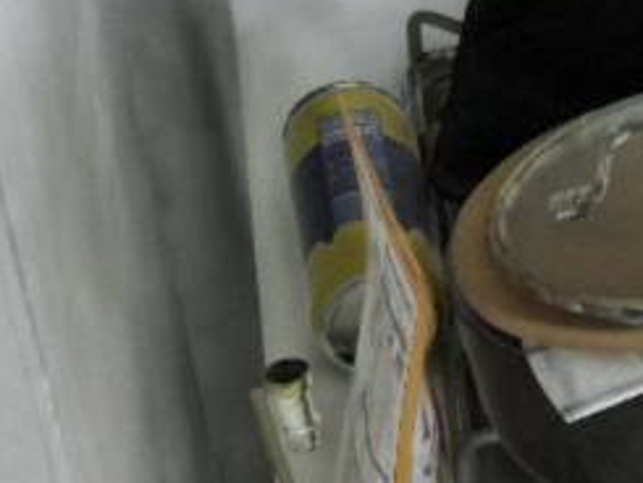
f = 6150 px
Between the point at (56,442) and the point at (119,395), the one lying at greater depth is the point at (119,395).
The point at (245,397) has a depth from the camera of 324 centimetres.
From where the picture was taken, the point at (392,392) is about 238 centimetres away.
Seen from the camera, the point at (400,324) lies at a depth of 237 centimetres.
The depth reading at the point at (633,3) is 273 centimetres.
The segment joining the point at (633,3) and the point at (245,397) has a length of 57 centimetres.
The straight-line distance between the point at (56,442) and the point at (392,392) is 20 centimetres.
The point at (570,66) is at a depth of 270 centimetres.
